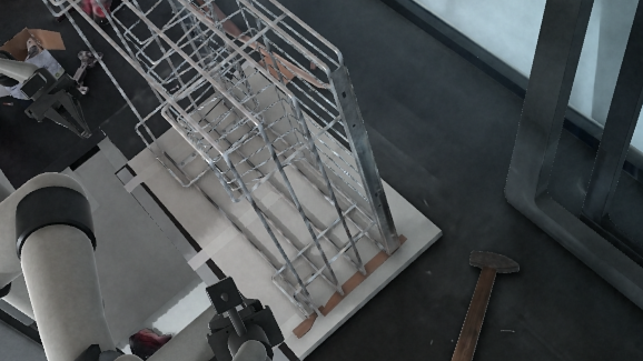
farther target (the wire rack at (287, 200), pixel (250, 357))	the wire rack at (287, 200)
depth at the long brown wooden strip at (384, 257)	1.29 m
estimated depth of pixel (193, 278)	2.20 m
